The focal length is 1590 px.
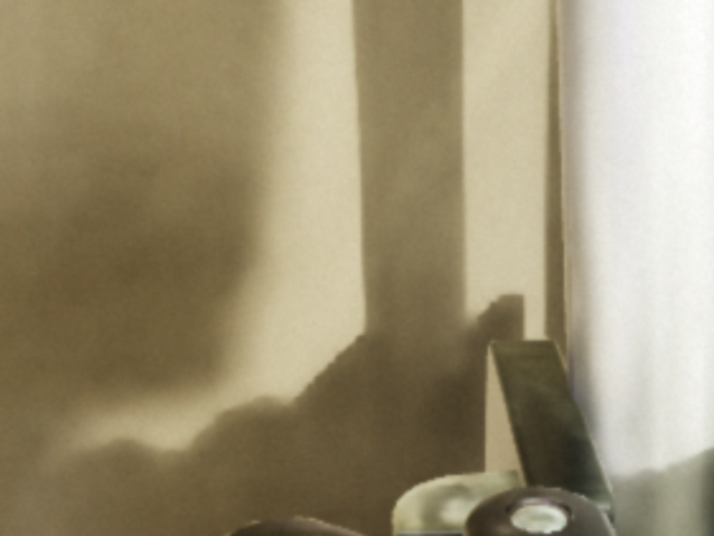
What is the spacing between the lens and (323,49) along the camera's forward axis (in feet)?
0.56

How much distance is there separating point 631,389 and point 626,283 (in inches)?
0.41

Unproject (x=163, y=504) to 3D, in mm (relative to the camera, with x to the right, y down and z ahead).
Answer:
(-20, 25, 166)

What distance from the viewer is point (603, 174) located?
140 millimetres

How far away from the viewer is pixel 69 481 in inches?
6.10

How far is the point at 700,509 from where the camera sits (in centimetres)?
14.8

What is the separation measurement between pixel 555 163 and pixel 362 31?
4.6 centimetres

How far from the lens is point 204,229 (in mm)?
162

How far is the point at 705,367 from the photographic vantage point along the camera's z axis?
0.470 feet

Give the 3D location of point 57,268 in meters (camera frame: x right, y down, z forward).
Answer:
(-0.028, 0.000, 0.148)

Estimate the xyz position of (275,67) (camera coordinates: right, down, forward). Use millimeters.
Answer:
(-8, -21, 165)

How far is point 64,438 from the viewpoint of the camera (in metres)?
0.15

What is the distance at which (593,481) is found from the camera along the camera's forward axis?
136 mm

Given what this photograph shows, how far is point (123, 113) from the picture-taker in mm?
150
